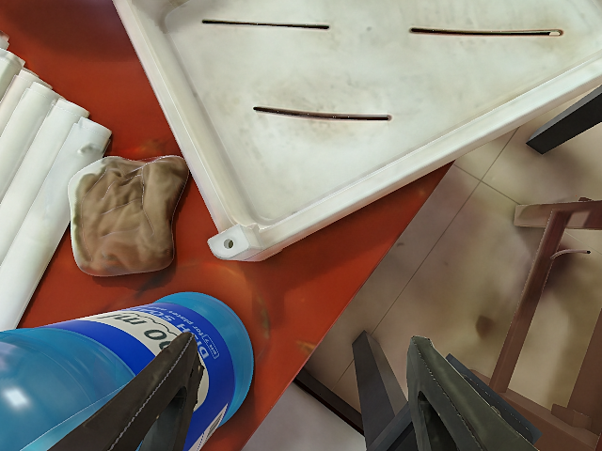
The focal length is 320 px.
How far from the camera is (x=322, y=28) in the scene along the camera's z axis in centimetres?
31.7

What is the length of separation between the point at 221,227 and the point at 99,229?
0.419 feet

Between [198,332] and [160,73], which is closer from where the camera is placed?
[198,332]

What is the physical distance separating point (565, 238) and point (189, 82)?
32.60 inches

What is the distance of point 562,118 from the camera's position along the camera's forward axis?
2.071ft

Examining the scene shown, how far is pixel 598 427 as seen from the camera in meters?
0.44

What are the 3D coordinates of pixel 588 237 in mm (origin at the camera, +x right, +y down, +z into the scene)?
(638, 26, 716)

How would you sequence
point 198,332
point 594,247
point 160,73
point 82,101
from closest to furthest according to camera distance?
point 198,332
point 160,73
point 82,101
point 594,247

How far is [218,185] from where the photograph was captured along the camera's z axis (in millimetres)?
259

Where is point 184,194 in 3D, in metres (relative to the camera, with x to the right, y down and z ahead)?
(-0.113, -0.030, 0.313)

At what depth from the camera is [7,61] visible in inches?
12.43

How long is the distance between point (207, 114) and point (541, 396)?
859 mm

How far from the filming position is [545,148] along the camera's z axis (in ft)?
2.38

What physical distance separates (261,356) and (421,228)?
587 mm

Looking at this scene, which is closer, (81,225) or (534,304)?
(81,225)

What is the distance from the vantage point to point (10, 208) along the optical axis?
12.33 inches

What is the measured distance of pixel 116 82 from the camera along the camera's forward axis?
338 millimetres
